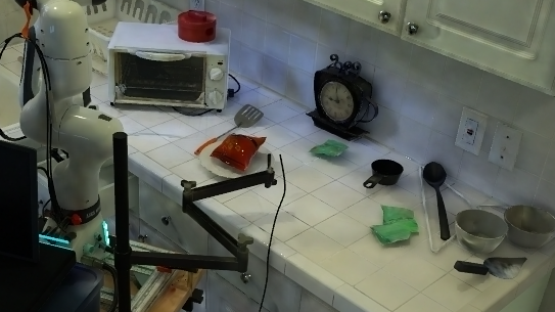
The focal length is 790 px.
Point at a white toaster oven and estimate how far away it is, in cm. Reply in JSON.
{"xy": [199, 78], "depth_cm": 242.3}
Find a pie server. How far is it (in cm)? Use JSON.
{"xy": [505, 272], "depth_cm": 188.2}
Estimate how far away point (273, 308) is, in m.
2.022
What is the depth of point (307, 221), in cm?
202.4
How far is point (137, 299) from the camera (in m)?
1.872
